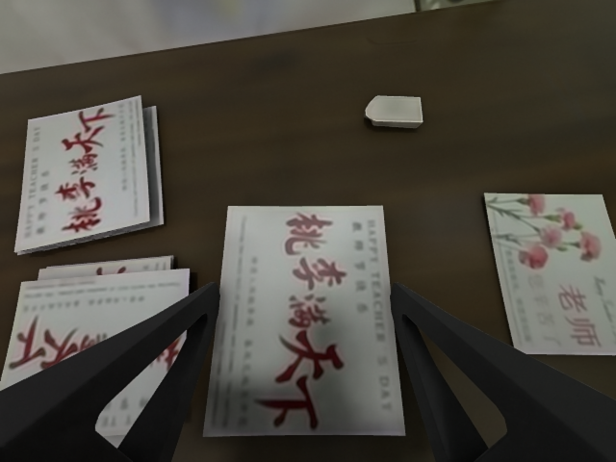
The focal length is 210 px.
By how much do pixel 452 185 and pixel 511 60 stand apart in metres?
0.15

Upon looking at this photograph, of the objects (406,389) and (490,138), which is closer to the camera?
(406,389)

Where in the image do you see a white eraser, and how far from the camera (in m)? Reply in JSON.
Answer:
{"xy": [405, 116], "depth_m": 0.166}

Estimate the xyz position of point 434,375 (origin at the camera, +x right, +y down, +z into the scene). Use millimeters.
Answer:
(50, 57, 81)

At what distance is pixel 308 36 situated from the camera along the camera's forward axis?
0.20 m

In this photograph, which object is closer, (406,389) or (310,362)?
(310,362)

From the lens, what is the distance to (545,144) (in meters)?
0.17

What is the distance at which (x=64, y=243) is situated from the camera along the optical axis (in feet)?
0.48

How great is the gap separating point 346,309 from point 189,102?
0.22 metres

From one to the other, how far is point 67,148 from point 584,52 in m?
0.46

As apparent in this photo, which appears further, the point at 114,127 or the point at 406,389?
the point at 114,127

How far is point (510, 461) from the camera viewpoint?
0.05 metres

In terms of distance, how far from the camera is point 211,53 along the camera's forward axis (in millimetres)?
198

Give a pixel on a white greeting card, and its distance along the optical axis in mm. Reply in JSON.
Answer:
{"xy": [270, 357], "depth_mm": 101}

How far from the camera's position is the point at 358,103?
0.600ft

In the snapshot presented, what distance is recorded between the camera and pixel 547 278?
0.470 feet

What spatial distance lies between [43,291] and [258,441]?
0.17m

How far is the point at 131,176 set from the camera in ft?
0.50

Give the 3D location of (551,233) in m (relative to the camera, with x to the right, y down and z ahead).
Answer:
(0.179, 0.002, 0.151)
